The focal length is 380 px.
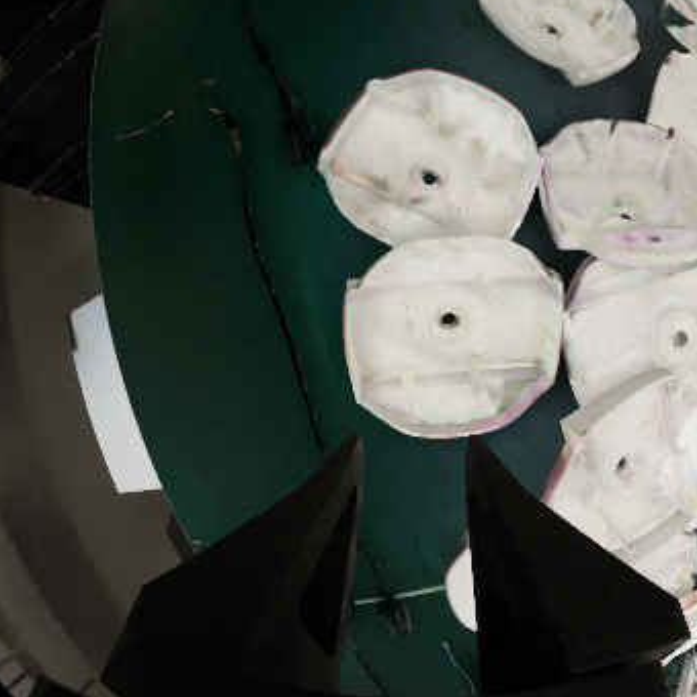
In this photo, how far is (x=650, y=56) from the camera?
15.7 centimetres

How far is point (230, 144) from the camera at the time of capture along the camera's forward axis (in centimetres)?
22.6

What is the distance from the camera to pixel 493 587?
0.077 metres

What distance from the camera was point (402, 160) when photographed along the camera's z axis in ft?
0.630

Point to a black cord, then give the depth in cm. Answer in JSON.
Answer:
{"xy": [275, 304], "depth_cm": 22.5}

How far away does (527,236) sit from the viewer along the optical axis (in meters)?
0.196

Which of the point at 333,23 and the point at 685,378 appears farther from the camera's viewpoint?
the point at 333,23

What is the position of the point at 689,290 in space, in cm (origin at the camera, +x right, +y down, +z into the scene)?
(17.4, -2.5, 13.8)

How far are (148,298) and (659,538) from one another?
0.365 m

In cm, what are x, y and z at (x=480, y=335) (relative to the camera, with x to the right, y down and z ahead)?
(7.0, -0.6, 19.4)

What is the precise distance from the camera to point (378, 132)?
192 mm

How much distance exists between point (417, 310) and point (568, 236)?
86 mm

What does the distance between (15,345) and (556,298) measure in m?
1.989

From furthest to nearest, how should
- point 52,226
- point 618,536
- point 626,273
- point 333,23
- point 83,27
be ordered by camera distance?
point 52,226
point 83,27
point 333,23
point 626,273
point 618,536

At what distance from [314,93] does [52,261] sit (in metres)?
1.540

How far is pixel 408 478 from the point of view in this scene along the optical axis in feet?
0.736

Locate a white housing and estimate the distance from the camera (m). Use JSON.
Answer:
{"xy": [497, 384], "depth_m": 0.191}

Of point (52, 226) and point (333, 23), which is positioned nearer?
point (333, 23)

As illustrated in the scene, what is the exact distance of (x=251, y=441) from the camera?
0.796 feet
